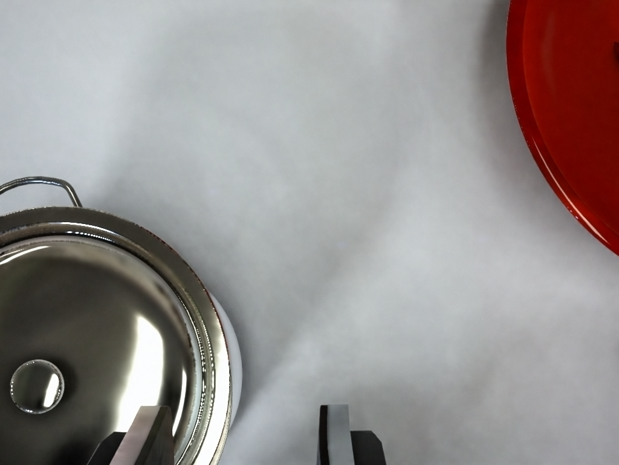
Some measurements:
Which direction along each gripper axis, and how far, to get the fingertips on pixel <92, 98>? Tell me briefly.
You'd move 70 millimetres to the left, 70 millimetres up and 137 millimetres forward.
What planar move lines the claw up with pixel <237, 236>, no forward motion? Tell me briefly.
You'd go 13 millimetres to the left and 18 millimetres up.
Gripper needs to face pixel <30, 267>. What's the shift across and up/down? Tell me briefly.
Move 64 millimetres to the left and 28 millimetres up.
